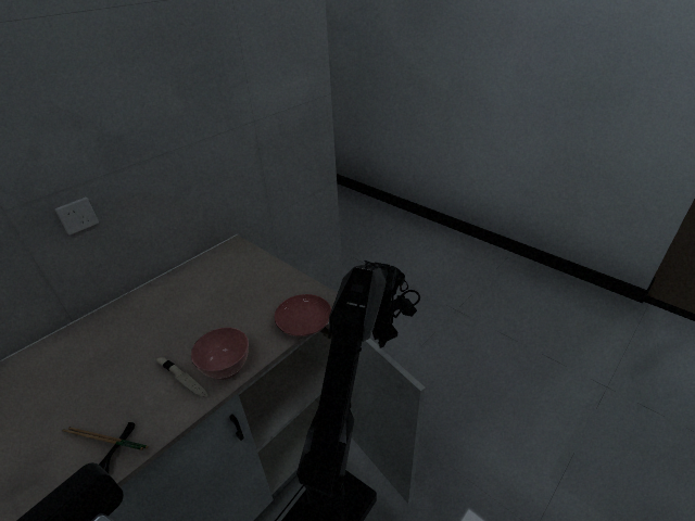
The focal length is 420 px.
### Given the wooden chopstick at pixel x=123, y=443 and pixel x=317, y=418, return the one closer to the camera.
pixel x=317, y=418

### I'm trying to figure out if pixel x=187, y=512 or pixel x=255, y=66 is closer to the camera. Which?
pixel x=187, y=512

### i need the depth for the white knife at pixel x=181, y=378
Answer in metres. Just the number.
1.12

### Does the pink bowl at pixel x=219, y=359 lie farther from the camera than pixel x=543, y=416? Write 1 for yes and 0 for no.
0

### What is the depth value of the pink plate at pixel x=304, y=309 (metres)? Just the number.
1.31

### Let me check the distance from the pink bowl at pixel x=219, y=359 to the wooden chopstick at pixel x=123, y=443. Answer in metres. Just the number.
0.29

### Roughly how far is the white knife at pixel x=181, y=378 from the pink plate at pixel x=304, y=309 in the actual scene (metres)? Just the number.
0.39

